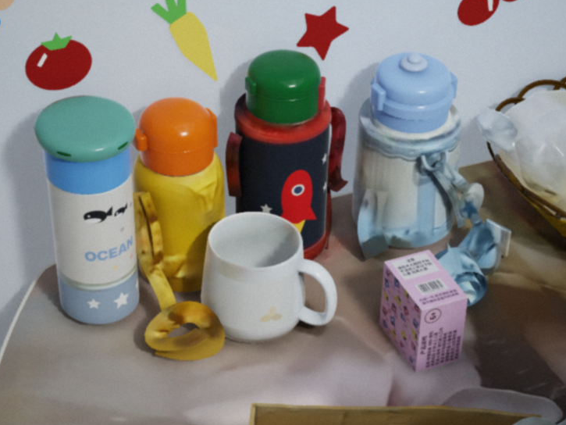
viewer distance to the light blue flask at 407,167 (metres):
1.228
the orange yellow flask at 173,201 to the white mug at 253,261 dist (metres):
0.103
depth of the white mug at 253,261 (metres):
1.227
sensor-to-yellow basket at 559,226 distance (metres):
1.248
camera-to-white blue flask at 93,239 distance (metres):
1.135
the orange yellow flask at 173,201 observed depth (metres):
1.169
